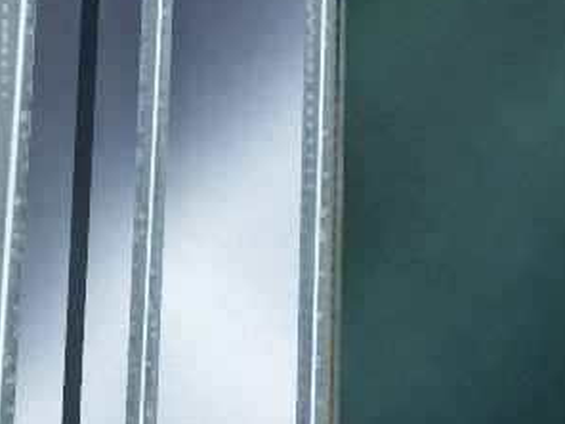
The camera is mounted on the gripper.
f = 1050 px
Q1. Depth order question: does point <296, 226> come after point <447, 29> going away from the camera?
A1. No

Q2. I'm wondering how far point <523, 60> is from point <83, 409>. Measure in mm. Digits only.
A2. 125

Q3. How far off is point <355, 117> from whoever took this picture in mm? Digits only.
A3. 182

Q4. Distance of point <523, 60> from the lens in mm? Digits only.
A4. 187

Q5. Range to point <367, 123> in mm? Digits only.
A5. 182

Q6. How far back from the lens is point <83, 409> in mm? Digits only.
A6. 84

